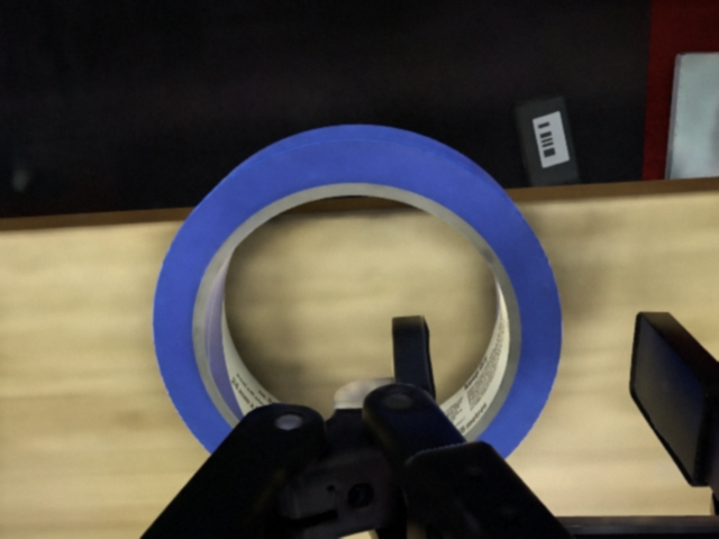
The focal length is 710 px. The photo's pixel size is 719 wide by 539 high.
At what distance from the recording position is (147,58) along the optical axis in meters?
0.983

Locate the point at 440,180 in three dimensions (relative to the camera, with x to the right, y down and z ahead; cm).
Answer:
(1.9, -2.1, 16.3)

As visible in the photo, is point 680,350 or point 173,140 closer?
point 680,350

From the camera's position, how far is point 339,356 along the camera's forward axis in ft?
0.674

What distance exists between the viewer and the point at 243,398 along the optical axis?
7.66 inches

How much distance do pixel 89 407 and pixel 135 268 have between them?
0.157ft

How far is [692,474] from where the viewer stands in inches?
5.30

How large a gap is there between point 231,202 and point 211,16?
2.872 feet

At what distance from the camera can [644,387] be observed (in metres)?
0.159

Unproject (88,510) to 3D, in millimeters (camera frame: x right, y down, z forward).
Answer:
(-86, 77, 226)

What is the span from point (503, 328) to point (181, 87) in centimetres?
90.0

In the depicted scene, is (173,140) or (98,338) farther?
(173,140)

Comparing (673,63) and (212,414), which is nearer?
(212,414)

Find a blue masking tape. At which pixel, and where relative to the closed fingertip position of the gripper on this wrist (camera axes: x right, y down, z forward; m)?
(524, 338), offset (0.001, -0.001, 0.007)

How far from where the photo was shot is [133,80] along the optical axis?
99.3cm

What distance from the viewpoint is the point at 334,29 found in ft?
3.152

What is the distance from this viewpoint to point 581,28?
949mm

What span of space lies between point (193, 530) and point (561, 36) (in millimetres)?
974
